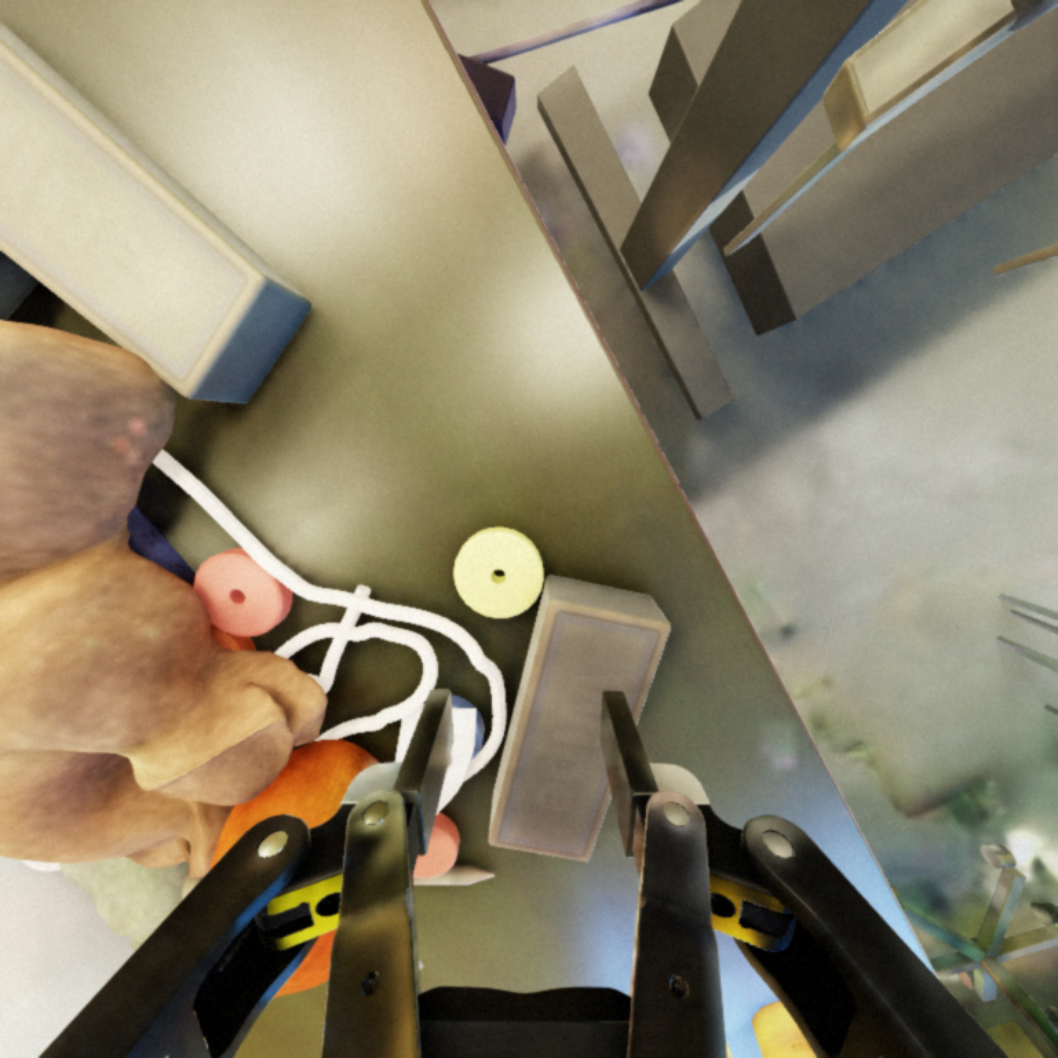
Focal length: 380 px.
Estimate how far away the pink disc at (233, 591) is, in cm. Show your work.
Real size ≈ 3.9 cm
Edges: (202, 564), (274, 626)
Size in the image = sqrt((274 - 202)^2 + (626 - 564)^2) = 95 px
Depth = focal length * real size / size in the image = 380 * 3.9 / 95 = 15.6 cm
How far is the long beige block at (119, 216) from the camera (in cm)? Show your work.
Real size ≈ 5.2 cm
Edges: (52, 291), (163, 168)
Size in the image = sqrt((163 - 52)^2 + (291 - 168)^2) = 166 px
Depth = focal length * real size / size in the image = 380 * 5.2 / 166 = 11.9 cm
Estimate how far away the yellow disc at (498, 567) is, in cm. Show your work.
Real size ≈ 4.0 cm
Edges: (498, 527), (498, 618)
Size in the image = 618 - 527 = 91 px
Depth = focal length * real size / size in the image = 380 * 4.0 / 91 = 16.7 cm
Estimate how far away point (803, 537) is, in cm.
92.0
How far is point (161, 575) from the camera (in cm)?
14.5
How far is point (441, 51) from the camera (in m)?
0.123
